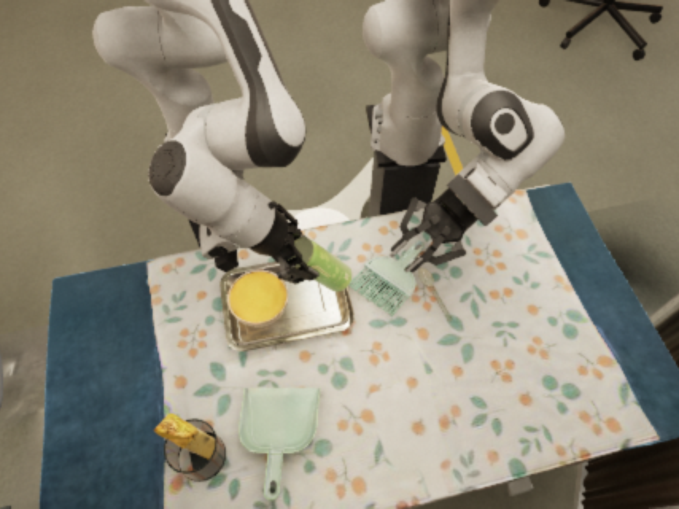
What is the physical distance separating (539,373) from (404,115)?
0.610m

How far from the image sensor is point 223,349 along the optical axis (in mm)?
1018

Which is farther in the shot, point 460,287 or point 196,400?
point 460,287

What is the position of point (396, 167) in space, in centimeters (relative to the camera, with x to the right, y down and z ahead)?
(14.0, -21.2, 126.9)

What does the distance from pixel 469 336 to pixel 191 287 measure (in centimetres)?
57.9

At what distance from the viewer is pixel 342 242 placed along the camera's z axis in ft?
3.772

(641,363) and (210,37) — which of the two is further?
(641,363)

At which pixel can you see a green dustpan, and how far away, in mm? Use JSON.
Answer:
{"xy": [279, 435], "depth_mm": 929}

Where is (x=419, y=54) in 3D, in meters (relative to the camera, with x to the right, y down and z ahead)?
(0.154, -0.387, 1.004)

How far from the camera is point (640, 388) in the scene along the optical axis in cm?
97.6

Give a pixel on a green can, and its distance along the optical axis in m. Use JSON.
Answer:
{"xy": [329, 274], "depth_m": 0.937}

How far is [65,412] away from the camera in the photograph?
0.954 meters

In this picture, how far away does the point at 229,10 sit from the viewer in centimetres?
63.1

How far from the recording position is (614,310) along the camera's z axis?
3.487 feet

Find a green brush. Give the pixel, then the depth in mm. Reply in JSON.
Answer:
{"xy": [390, 275], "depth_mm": 1097}

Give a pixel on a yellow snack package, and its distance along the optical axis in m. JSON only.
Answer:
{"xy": [188, 433], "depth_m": 0.772}

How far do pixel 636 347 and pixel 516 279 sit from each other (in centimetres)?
26.5

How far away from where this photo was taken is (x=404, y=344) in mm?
1023

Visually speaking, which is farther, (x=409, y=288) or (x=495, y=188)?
(x=409, y=288)

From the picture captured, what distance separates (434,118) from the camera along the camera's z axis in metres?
1.184

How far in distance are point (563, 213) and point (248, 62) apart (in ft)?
2.792
